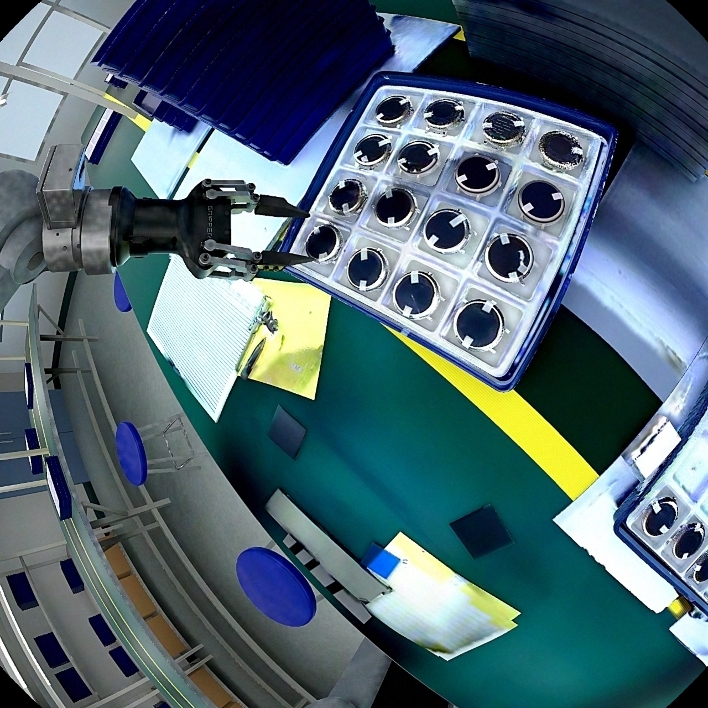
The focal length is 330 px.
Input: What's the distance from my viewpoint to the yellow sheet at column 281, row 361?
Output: 426 millimetres
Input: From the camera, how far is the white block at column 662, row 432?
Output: 201 millimetres
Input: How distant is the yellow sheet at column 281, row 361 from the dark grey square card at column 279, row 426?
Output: 89 millimetres
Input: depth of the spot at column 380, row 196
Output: 303 millimetres
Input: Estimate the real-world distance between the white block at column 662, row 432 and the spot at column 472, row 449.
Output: 203 millimetres
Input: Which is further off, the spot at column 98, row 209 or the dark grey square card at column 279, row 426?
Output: the dark grey square card at column 279, row 426
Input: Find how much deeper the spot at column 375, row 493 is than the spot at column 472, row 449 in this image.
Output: 50 millimetres
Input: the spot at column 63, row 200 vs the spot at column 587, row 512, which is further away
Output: the spot at column 587, row 512
